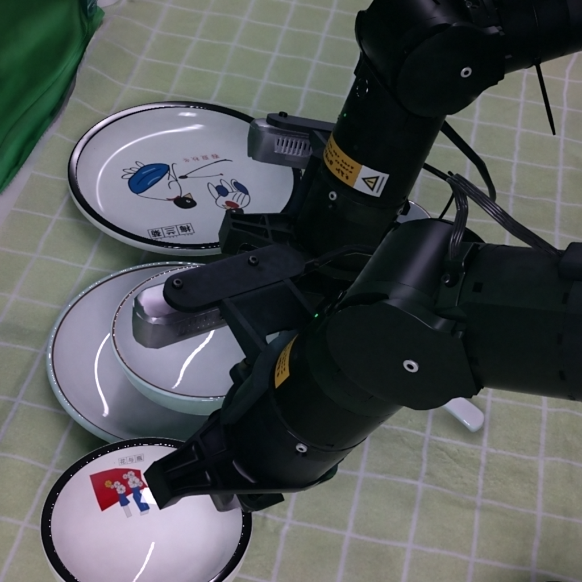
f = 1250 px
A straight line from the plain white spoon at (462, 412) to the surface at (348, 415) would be thirty-three centimetres long.
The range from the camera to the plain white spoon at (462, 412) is eighty-six centimetres.
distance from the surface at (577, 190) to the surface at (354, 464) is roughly thirty-seven centimetres
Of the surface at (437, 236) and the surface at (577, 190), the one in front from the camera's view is the surface at (437, 236).
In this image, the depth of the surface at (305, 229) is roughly seventy-six centimetres.
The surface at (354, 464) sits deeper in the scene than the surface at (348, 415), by twenty-eight centimetres.
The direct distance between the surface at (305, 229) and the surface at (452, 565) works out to twenty-three centimetres.
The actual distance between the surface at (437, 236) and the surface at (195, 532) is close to twenty-eight centimetres.
